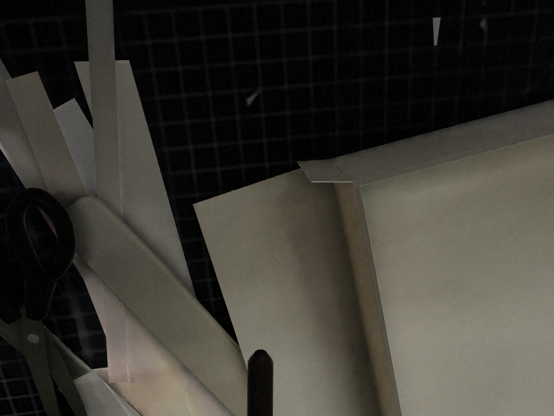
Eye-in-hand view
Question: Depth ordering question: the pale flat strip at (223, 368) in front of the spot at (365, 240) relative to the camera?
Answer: nope

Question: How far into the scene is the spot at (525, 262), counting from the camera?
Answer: Approximately 20.5 cm.

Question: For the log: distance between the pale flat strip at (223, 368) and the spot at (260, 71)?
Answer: My estimate is 13.3 cm.

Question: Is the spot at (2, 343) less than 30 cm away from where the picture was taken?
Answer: yep

